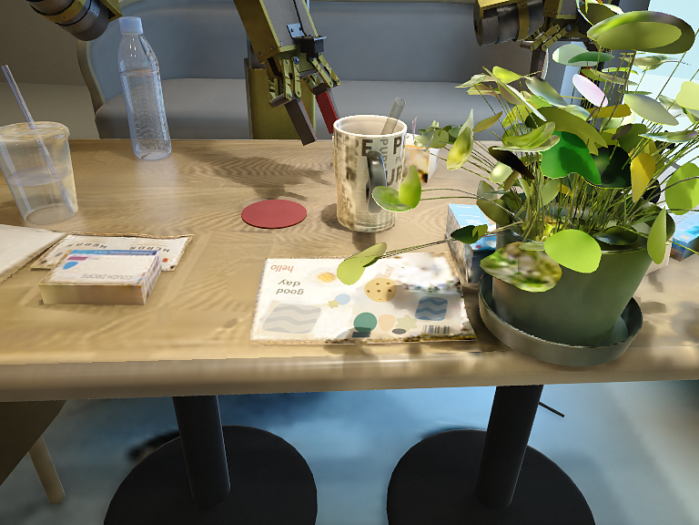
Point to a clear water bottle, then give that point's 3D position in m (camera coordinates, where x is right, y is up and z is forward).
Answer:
(141,81), at (-0.323, 0.280, 0.822)

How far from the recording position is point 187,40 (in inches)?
94.27

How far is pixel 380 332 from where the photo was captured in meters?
0.505

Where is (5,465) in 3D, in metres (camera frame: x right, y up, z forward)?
(-0.530, -0.312, 0.817)

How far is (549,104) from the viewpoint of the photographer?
43.0cm

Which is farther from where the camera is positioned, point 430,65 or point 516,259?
point 430,65

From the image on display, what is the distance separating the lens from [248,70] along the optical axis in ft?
3.609

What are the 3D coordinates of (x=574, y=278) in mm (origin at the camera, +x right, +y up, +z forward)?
(186, -13, 437)

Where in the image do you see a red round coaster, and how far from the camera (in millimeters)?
(288, 211), 729 millimeters

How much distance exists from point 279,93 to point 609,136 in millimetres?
434

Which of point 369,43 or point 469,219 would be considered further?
point 369,43

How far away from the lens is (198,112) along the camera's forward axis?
1959 millimetres

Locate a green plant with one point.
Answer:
[580,263]

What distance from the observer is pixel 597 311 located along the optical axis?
1.504ft

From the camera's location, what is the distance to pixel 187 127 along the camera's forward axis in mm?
1950

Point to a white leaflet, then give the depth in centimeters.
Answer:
[309,289], 56.5 centimeters

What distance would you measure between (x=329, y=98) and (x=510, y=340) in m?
0.436

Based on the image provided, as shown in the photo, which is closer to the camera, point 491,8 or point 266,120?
point 491,8

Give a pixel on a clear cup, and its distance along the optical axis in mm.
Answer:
(25, 161), 631 mm

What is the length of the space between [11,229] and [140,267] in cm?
24.1

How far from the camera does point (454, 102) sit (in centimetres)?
216.1

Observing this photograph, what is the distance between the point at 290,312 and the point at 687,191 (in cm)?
35.6
